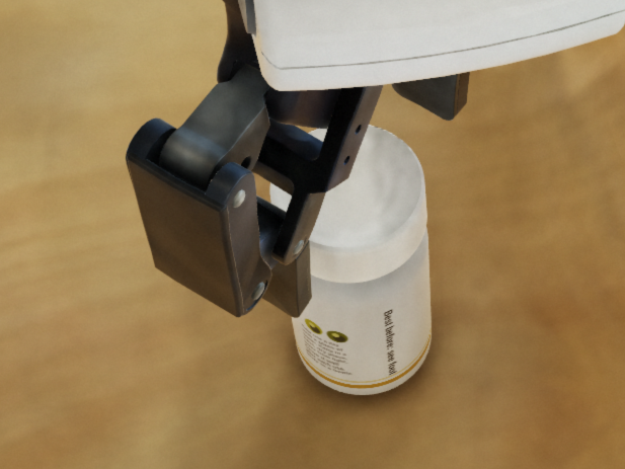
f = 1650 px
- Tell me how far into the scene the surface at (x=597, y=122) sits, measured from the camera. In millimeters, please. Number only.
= 563
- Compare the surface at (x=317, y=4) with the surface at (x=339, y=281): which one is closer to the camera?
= surface at (x=317, y=4)
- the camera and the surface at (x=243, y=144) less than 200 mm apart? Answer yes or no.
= No
